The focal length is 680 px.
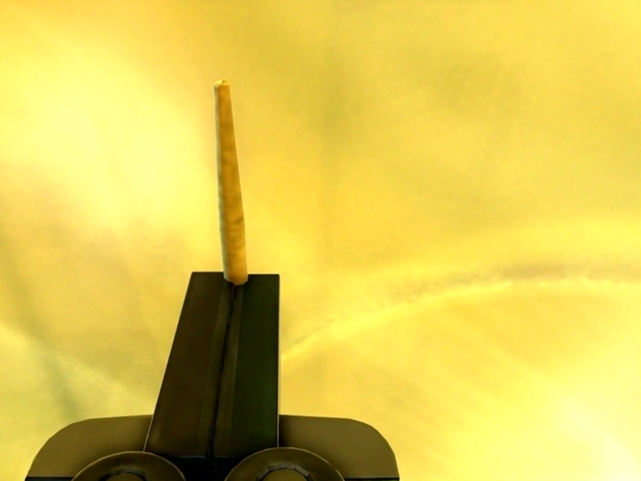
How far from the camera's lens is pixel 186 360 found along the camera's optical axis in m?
0.081

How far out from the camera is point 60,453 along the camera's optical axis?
71 mm

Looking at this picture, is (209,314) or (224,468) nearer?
(224,468)

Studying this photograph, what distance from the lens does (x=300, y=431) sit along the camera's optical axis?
0.076 metres

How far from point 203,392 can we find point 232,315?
16 mm

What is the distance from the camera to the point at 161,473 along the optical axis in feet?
0.205

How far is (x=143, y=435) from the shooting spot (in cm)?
7.4

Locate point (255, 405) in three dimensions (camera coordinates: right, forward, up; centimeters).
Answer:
(-0.7, 7.5, -1.8)

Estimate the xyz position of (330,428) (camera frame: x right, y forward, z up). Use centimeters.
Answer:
(0.1, 7.6, -2.1)

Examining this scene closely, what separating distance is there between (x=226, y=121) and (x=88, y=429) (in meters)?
0.038

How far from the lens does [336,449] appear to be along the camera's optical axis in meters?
0.073

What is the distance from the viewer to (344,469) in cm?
7.1

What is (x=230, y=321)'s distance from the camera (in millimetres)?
89

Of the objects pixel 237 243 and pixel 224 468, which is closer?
pixel 224 468

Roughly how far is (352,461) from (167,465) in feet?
0.065

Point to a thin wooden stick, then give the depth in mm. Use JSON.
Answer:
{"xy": [225, 157], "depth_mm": 81}
